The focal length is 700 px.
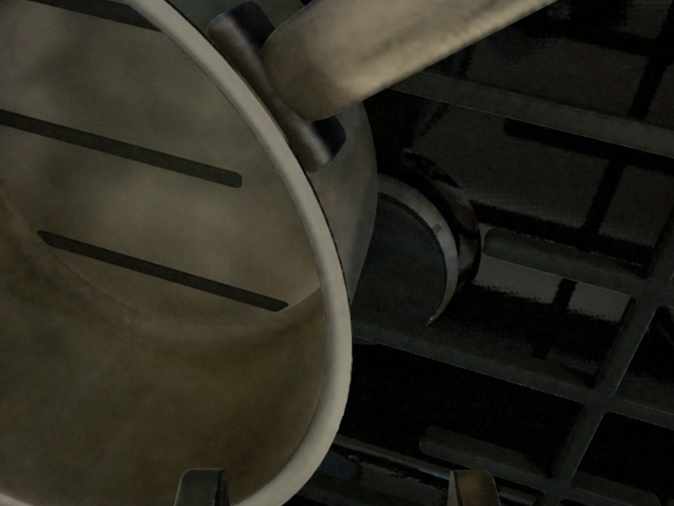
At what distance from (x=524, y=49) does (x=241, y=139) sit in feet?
0.38

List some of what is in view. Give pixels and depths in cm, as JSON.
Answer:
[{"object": "stove grate", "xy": [669, 247], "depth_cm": 22.9}]

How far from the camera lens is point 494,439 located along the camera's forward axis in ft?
1.23

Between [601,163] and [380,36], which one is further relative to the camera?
[601,163]

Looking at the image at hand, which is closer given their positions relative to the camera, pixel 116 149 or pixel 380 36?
pixel 380 36

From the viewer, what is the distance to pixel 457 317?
343 millimetres

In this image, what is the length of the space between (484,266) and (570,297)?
0.04 m

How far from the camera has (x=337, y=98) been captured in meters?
0.15

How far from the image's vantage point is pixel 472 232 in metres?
0.32

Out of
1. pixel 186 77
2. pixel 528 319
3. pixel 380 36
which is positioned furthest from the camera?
pixel 528 319

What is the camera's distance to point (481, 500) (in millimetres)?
112

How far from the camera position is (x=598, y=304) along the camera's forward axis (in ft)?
1.05

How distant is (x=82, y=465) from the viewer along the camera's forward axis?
24.5 cm

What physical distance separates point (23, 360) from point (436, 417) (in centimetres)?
21.0

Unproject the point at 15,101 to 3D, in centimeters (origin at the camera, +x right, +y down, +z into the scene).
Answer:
(-12.3, -5.8, 26.8)

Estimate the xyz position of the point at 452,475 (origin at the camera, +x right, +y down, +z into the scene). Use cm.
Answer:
(1.9, 3.7, 11.9)

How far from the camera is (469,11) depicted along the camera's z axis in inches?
4.83

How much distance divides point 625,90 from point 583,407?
0.12 m
